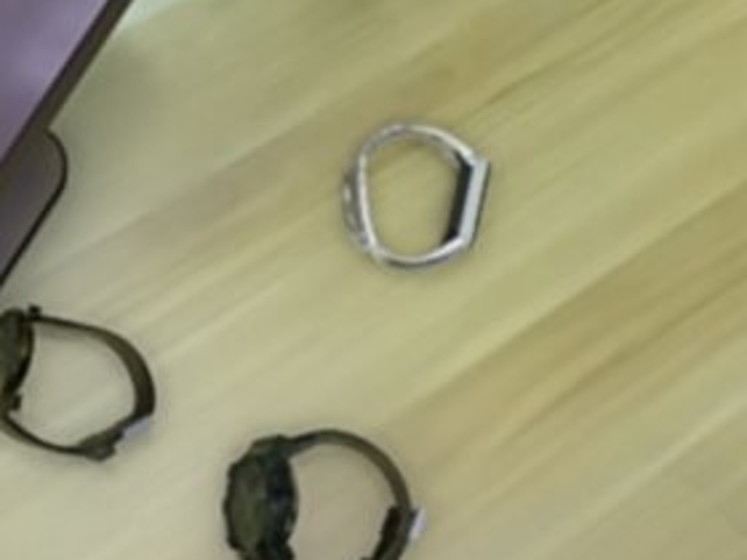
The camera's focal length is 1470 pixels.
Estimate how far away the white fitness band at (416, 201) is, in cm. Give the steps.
Physical size: about 7.0 cm
Opposite edges: (416, 125), (416, 268)
Size in the image = 268 - 125 = 143 px
Depth = focal length * physical size / size in the image = 1470 * 7.0 / 143 = 72.0 cm
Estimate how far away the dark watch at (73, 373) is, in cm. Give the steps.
Physical size: about 5.5 cm
Opposite edges: (48, 450), (89, 325)
Size in the image = sqrt((89 - 48)^2 + (450 - 325)^2) = 132 px
Depth = focal length * physical size / size in the image = 1470 * 5.5 / 132 = 61.2 cm
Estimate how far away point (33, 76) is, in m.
0.511
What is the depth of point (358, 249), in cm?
67.9
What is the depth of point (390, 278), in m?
0.679
